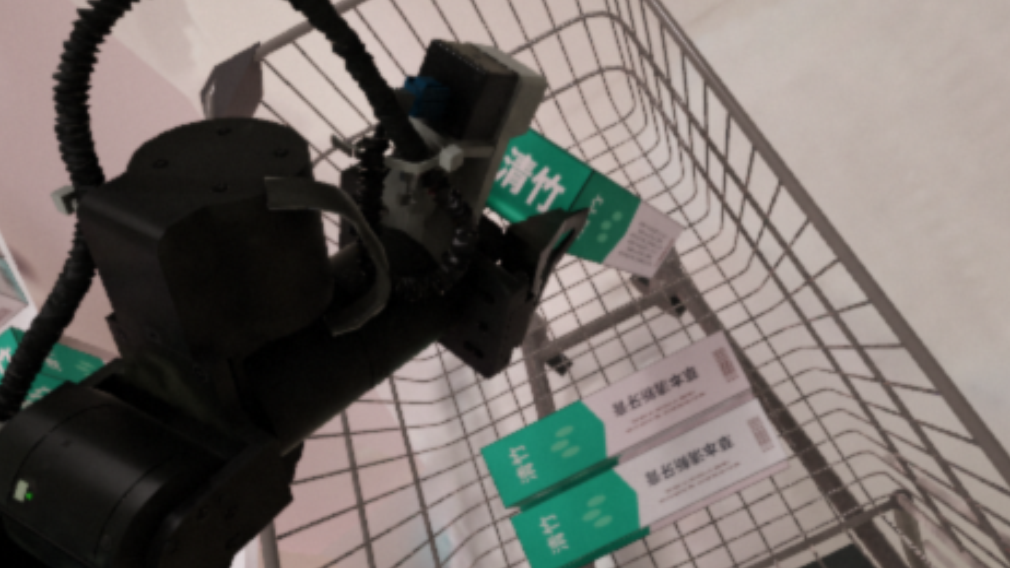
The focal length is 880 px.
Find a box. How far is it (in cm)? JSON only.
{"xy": [611, 431], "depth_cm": 70.4}
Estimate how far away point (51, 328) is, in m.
0.299
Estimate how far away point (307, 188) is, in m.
0.284
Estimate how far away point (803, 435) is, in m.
1.055
